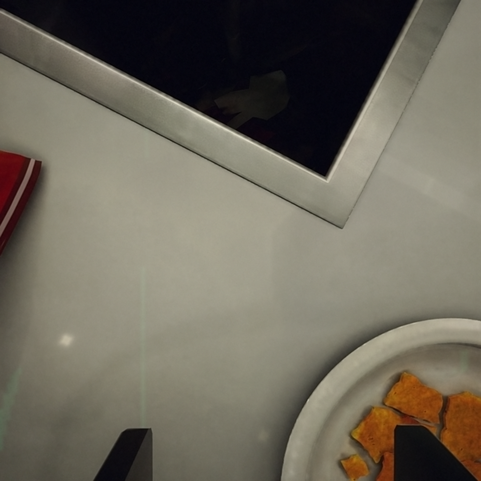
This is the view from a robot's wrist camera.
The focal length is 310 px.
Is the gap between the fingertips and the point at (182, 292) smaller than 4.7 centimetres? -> no
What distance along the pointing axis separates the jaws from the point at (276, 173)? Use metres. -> 0.073 metres forward.
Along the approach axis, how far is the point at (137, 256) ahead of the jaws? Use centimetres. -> Still 7.2 centimetres.
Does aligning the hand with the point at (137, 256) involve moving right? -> no
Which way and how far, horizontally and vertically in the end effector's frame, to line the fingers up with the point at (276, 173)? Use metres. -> In the tool frame, pointing the fingers straight at the point at (276, 173) calls for a shift of 0.009 metres right and 0.081 metres up.
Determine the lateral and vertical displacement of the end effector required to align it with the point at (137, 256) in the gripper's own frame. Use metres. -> Move the gripper 0.057 metres left and 0.042 metres up.
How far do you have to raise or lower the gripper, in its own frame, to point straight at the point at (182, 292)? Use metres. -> The up/down move of the end effector in its own frame that lines it up with the point at (182, 292) is 0.025 metres up.
